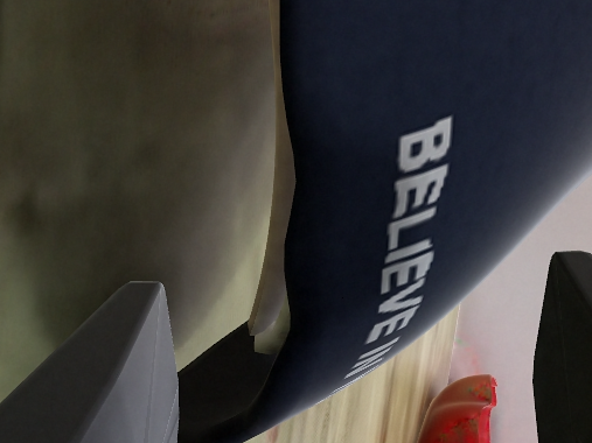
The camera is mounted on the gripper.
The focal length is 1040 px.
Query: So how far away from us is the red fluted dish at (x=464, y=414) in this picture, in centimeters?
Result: ~60.4 centimeters
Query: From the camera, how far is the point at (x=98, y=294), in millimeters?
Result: ~155 millimeters
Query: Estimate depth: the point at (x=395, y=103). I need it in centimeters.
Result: ~8.4 centimeters
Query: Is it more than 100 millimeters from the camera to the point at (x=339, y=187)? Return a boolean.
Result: False
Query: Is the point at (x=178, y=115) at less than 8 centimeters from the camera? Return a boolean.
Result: False
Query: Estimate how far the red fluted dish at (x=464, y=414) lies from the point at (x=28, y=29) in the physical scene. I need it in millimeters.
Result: ~516 millimeters
